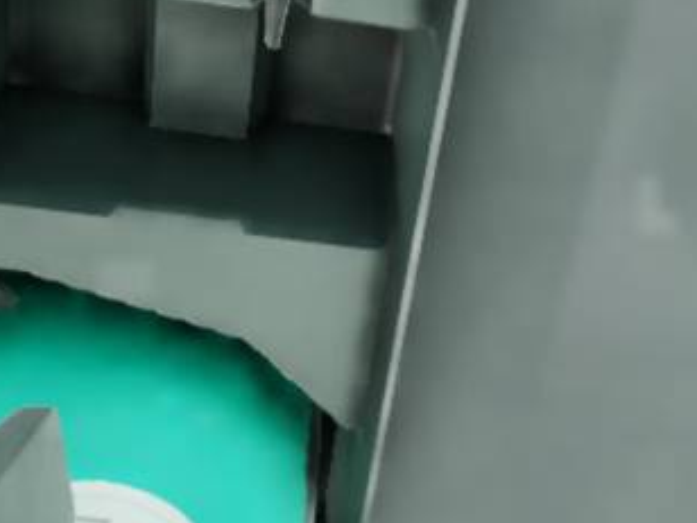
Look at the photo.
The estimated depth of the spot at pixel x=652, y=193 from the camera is 20 cm.
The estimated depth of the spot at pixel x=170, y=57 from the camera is 18 cm.
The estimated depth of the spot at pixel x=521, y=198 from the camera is 21 cm.
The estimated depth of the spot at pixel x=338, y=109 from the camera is 19 cm.
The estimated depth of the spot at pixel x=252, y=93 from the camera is 19 cm.
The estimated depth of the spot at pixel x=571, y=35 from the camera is 19 cm.
